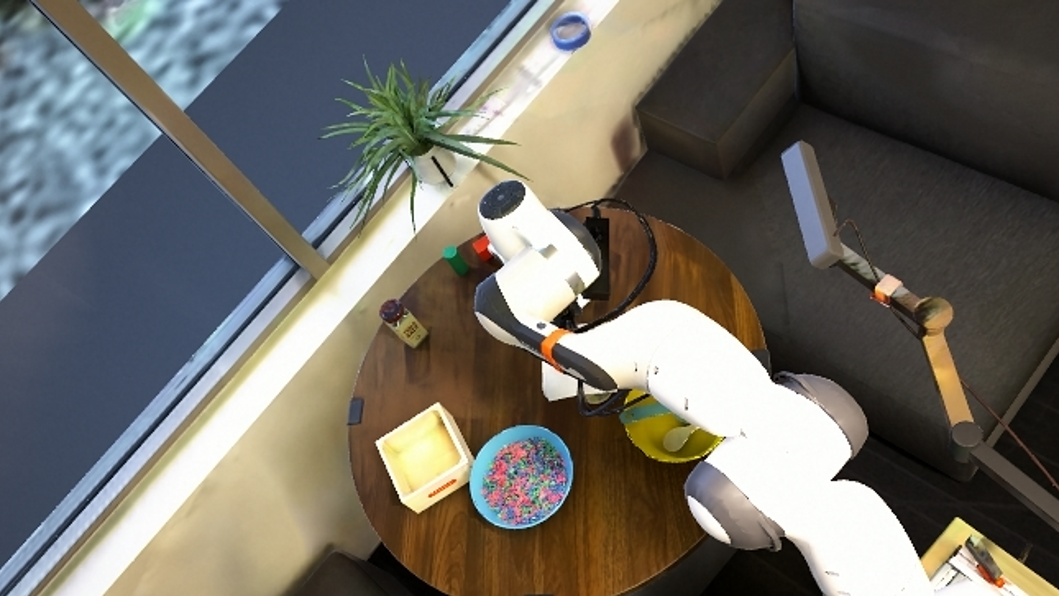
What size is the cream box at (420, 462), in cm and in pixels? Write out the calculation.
True span ≈ 14.1 cm
Edge pixels: (392, 480), (462, 436)
Span in pixels = √((462 - 392)² + (480 - 436)²) = 83 px
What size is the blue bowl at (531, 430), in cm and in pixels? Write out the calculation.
True span ≈ 16.9 cm
Edge pixels: (521, 425), (521, 528)
Span in pixels = 528 - 425 = 103 px
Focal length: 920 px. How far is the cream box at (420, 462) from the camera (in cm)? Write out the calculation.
Distance = focal length · true span / span in pixels = 920 · 14.1 / 83 = 156.3 cm
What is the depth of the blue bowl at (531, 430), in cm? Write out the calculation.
Distance = focal length · true span / span in pixels = 920 · 16.9 / 103 = 151.0 cm
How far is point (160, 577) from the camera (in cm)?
205.7
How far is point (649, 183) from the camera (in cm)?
255.9
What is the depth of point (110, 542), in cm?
200.3
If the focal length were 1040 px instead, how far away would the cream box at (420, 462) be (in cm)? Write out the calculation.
Distance = focal length · true span / span in pixels = 1040 · 14.1 / 83 = 176.7 cm
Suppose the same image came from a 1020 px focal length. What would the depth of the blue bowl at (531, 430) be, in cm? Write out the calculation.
Distance = focal length · true span / span in pixels = 1020 · 16.9 / 103 = 167.4 cm
